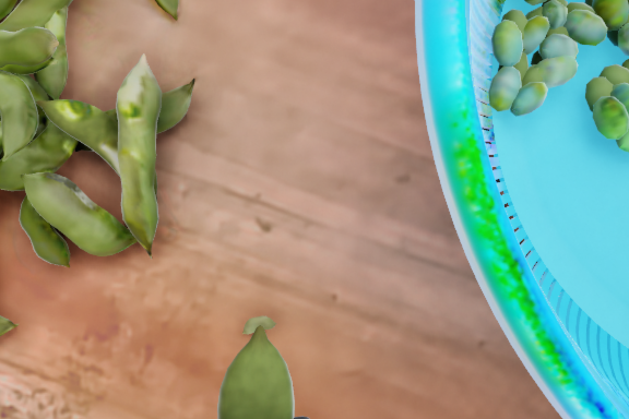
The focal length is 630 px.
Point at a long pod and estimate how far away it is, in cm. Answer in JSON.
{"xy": [139, 196], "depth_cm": 19.7}
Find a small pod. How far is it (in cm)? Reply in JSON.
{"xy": [78, 117], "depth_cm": 19.9}
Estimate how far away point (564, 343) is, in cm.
12.1
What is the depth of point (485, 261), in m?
0.125
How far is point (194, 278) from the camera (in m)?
0.217
